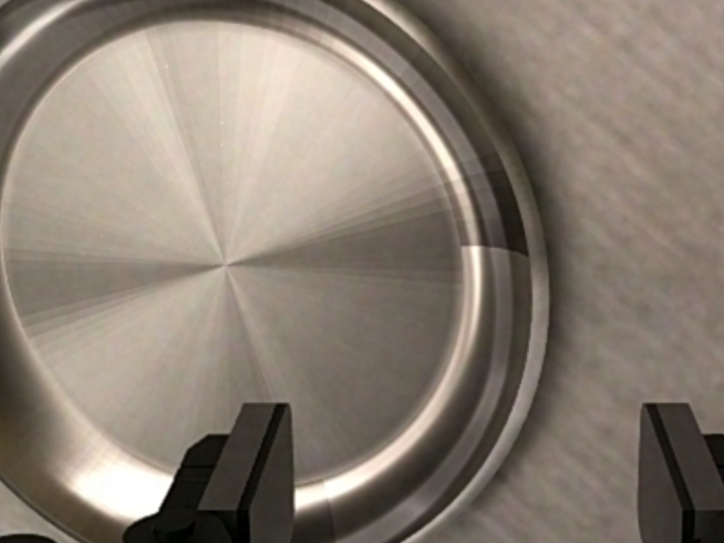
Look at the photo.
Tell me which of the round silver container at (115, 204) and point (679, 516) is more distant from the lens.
the round silver container at (115, 204)
